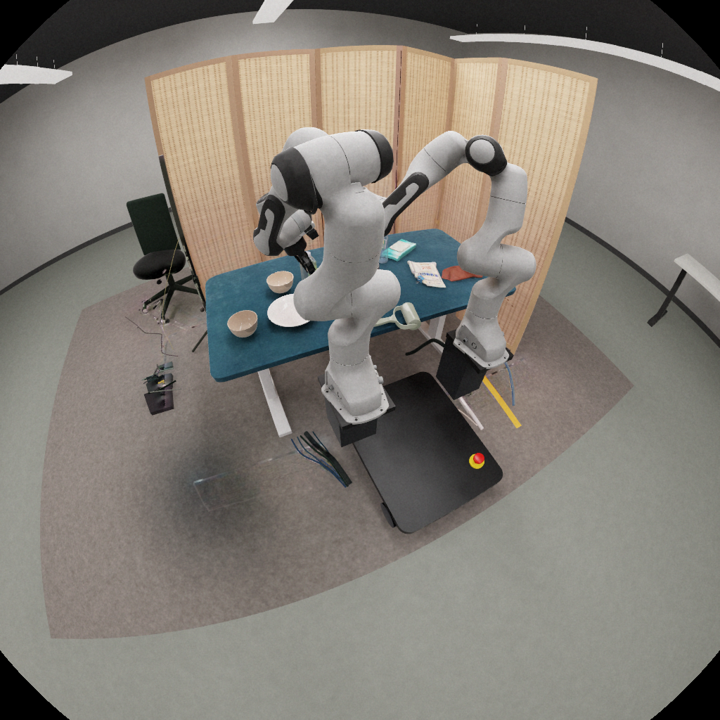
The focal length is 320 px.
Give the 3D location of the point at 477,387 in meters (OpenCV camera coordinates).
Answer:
(0.502, 0.115, 1.294)

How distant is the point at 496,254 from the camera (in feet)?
2.729

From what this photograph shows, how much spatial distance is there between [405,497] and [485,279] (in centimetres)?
88.6

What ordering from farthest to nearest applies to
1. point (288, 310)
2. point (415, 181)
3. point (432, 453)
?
point (432, 453) → point (288, 310) → point (415, 181)

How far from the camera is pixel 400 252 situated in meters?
1.523

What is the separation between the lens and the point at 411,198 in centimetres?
83.3

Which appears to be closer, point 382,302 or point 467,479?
point 382,302

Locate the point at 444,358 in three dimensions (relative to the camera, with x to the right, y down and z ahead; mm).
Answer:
(338, -7, 1242)

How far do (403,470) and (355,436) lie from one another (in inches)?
12.83

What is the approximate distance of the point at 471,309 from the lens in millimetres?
1009

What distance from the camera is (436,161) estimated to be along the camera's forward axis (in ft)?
2.520

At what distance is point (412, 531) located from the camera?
1105 millimetres

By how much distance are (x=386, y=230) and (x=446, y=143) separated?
0.325 meters

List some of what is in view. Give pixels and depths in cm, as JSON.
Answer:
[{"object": "white sugar bag", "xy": [435, 279], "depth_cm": 139.1}, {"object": "light green lint roller", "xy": [410, 322], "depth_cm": 114.5}, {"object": "beige bowl", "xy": [237, 324], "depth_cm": 116.8}]

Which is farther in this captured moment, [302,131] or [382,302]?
[382,302]

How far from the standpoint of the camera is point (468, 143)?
0.669 meters

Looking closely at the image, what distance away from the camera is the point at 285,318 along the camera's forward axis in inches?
47.69

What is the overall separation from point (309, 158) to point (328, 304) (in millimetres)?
322
